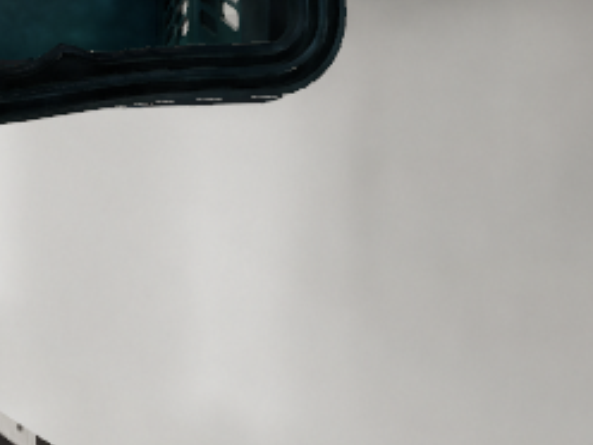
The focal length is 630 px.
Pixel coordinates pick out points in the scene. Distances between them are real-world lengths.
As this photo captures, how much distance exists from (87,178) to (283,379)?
20.0 cm

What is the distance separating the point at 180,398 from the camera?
0.43 metres

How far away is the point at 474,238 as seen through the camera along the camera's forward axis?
0.31 metres

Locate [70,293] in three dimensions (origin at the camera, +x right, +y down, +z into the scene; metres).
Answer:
(-0.179, 0.057, 0.479)

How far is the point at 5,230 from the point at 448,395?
1.253ft

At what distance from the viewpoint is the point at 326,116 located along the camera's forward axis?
1.090 feet

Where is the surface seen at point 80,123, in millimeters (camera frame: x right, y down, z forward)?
(-159, -73, 439)

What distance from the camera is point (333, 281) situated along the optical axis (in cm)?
34.8

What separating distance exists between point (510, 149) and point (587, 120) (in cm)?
2.8

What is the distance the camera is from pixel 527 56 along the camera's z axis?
0.28 m

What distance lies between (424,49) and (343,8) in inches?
6.83

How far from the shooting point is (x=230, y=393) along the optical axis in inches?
15.80

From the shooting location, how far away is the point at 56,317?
0.50 meters

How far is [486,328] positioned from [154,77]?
0.23 m

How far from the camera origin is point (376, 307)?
33.7cm

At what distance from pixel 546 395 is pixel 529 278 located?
0.05m

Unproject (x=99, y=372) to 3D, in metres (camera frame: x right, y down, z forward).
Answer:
(-0.153, 0.117, 0.474)

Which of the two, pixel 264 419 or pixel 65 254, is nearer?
pixel 264 419

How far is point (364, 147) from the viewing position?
325 mm
